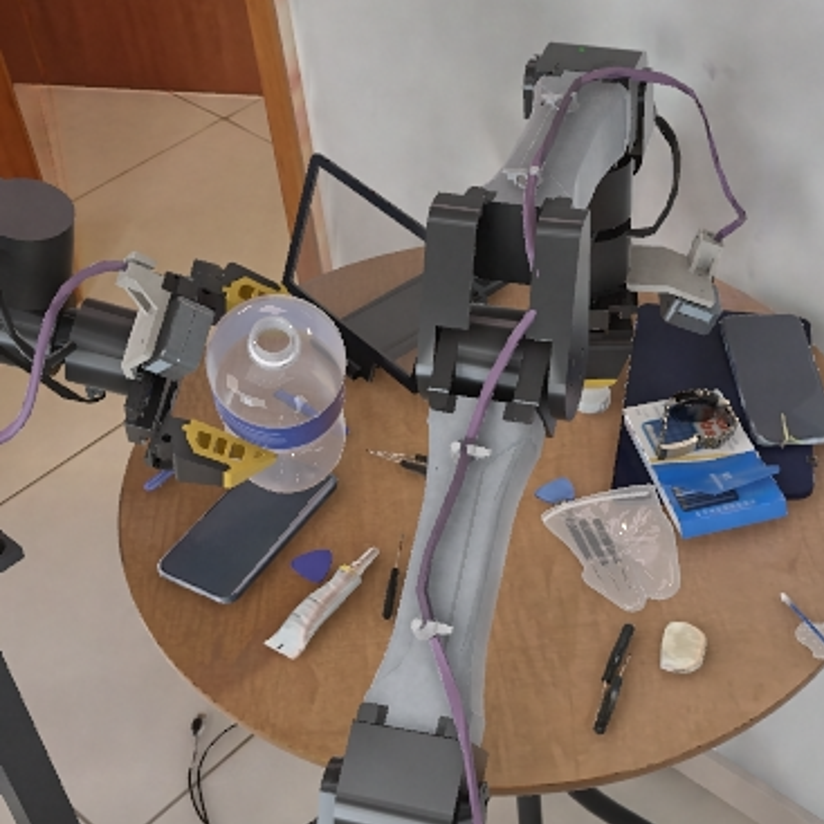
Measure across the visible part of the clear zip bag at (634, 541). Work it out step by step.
True size ≈ 7.2 cm
Endpoints: (581, 564), (670, 527)
Size in pixels = √((670 - 581)² + (564 - 527)²) = 96 px
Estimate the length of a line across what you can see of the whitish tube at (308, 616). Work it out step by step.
True size ≈ 8.1 cm
Endpoints: (278, 652), (351, 568)
Size in pixels = √((351 - 278)² + (652 - 568)²) = 111 px
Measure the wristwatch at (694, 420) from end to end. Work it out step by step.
True size ≈ 6.0 cm
Endpoints: (660, 428), (734, 412)
Size in pixels = √((734 - 660)² + (428 - 412)²) = 76 px
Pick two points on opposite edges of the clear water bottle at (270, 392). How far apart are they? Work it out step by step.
True size ≈ 8.3 cm
Endpoints: (211, 392), (345, 392)
Size in pixels = 345 - 211 = 134 px
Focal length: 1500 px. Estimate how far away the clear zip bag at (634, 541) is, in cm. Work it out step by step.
Distance = focal length · true size / size in pixels = 1500 · 7.2 / 96 = 112.5 cm
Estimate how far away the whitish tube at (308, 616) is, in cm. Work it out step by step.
Distance = focal length · true size / size in pixels = 1500 · 8.1 / 111 = 109.5 cm
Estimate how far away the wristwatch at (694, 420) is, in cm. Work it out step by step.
Distance = focal length · true size / size in pixels = 1500 · 6.0 / 76 = 118.4 cm
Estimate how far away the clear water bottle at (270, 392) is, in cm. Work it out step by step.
Distance = focal length · true size / size in pixels = 1500 · 8.3 / 134 = 92.9 cm
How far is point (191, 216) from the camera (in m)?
2.779
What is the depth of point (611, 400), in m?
1.241
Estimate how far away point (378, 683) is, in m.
0.828
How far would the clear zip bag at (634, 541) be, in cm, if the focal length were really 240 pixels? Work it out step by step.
Distance = focal length · true size / size in pixels = 240 · 7.2 / 96 = 18.0 cm
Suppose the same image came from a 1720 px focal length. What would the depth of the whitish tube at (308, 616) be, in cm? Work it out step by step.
Distance = focal length · true size / size in pixels = 1720 · 8.1 / 111 = 125.5 cm
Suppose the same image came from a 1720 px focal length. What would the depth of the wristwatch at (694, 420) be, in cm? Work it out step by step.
Distance = focal length · true size / size in pixels = 1720 · 6.0 / 76 = 135.8 cm
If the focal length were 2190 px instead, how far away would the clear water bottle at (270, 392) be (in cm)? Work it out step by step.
Distance = focal length · true size / size in pixels = 2190 · 8.3 / 134 = 135.6 cm
